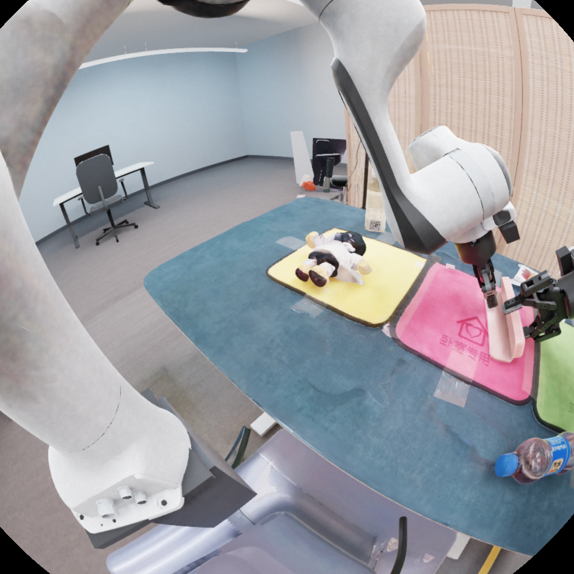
What's the distance to the pink mat @ column 438, row 305 from the camera position? Round it. Answer in a sentence. Answer: In camera coordinates, the pink mat @ column 438, row 305 has a depth of 44 cm.
how far behind the spot at column 391, row 18, depth-wise, is the plastic drink bottle @ column 516, row 452? Round it. Answer in a sentence. Answer: The depth gap between the spot at column 391, row 18 and the farther plastic drink bottle @ column 516, row 452 is 6 cm.
I need the actual distance from the spot at column 512, row 301 to the plastic drink bottle @ column 516, row 452, not the on-screen one. Round it. Answer in a sentence. Answer: The plastic drink bottle @ column 516, row 452 lies at a distance from the spot at column 512, row 301 of about 24 cm.
I need to know which is nearer the camera, the spot at column 437, row 339 or the spot at column 156, row 404. Answer in a sentence. Answer: From the camera's viewpoint, the closer of the spot at column 437, row 339 and the spot at column 156, row 404 is the spot at column 156, row 404.
How far into the scene is the spot at column 562, row 209, counting from the camera? Round it. Answer in a sentence. Answer: The spot at column 562, row 209 is at a depth of 56 cm.
17 cm — is the spot at column 512, row 301 closer than that to the camera? Answer: no
